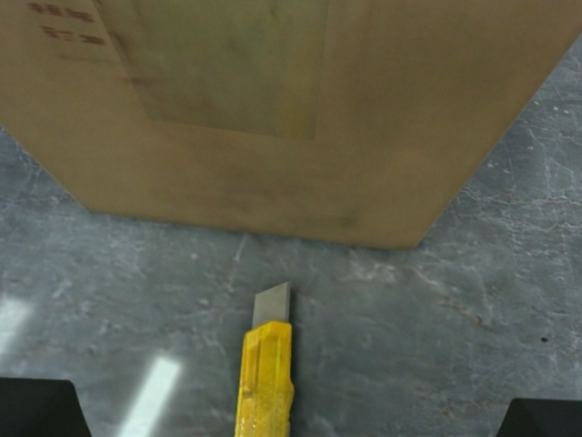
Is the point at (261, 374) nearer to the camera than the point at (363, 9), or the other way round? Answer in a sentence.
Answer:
The closer one is the point at (363, 9).
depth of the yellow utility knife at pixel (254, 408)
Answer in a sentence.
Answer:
It's about 17.4 cm away.
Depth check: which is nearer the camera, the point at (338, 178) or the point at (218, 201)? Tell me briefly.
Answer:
Looks like the point at (338, 178).
